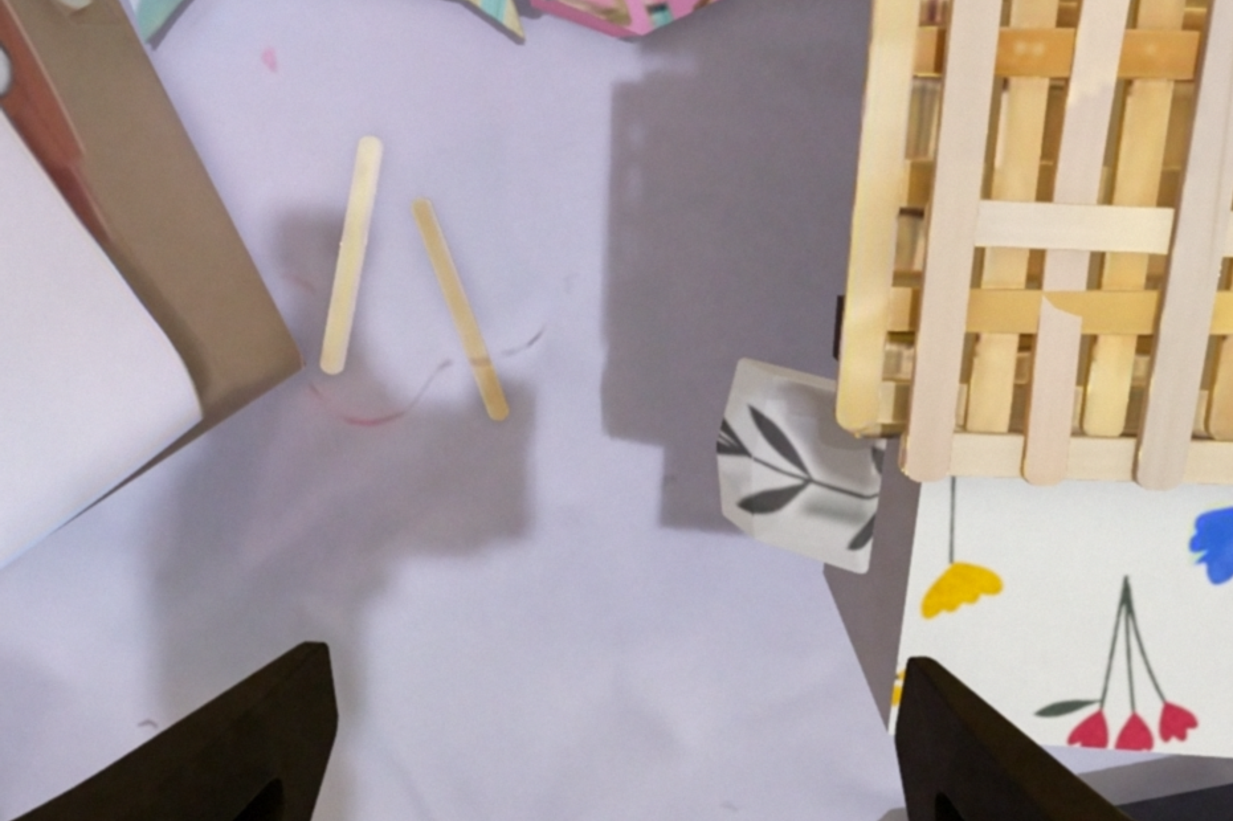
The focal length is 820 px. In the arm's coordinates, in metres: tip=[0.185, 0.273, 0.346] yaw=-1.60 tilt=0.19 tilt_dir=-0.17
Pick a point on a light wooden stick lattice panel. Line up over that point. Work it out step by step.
Light wooden stick lattice panel: at (948, 229)
Going straight down, the gripper lands at: (635, 317)
Gap right in the picture ≈ 0.061 m
Gap up in the picture ≈ 0.055 m
Picture right, in the arm's axes = (cos(yaw), sin(yaw)) = (cos(-1.60), sin(-1.60)) = (-0.029, -1.000)
Picture up, in the arm's axes = (-sin(yaw), cos(yaw)) = (1.000, -0.029)
Move = gap right × picture right + gap up × picture up = 0.061 × (-0.029, -1.000) + 0.055 × (1.000, -0.029) = (0.053, -0.063) m
New position = tip + move = (0.185, 0.273) + (0.053, -0.063) = (0.238, 0.210) m
Length of the move = √(0.053² + (-0.063)²) = 0.082 m
Lined up before moving (within 0.02 m)? 0.082 ≥ 0.02, so no
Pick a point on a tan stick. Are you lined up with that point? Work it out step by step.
Tan stick: at (450, 291)
Going straight down, the gripper lands at: (635, 317)
Gap right in the picture ≈ -0.080 m
Gap up in the picture ≈ 0.010 m
Picture right, in the arm's axes = (cos(yaw), sin(yaw)) = (cos(-1.60), sin(-1.60)) = (-0.029, -1.000)
Picture up, in the arm's axes = (-sin(yaw), cos(yaw)) = (1.000, -0.029)
Move = gap right × picture right + gap up × picture up = -0.080 × (-0.029, -1.000) + 0.010 × (1.000, -0.029) = (0.012, 0.080) m
New position = tip + move = (0.185, 0.273) + (0.012, 0.080) = (0.197, 0.353) m
Length of the move = √(0.012² + 0.080²) = 0.081 m
Lined up (within 0.02 m)? 0.081 ≥ 0.02, so no
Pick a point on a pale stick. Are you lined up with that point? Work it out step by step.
Pale stick: at (333, 342)
Going straight down, the gripper lands at: (635, 317)
Gap right in the picture ≈ -0.132 m
Gap up in the picture ≈ -0.015 m
Picture right, in the arm's axes = (cos(yaw), sin(yaw)) = (cos(-1.60), sin(-1.60)) = (-0.029, -1.000)
Picture up, in the arm's axes = (-sin(yaw), cos(yaw)) = (1.000, -0.029)
Move = gap right × picture right + gap up × picture up = -0.132 × (-0.029, -1.000) + (-0.015) × (1.000, -0.029) = (-0.011, 0.132) m
New position = tip + move = (0.185, 0.273) + (-0.011, 0.132) = (0.174, 0.405) m
Length of the move = √((-0.011)² + 0.132²) = 0.132 m
Lined up (within 0.02 m)? 0.132 ≥ 0.02, so no
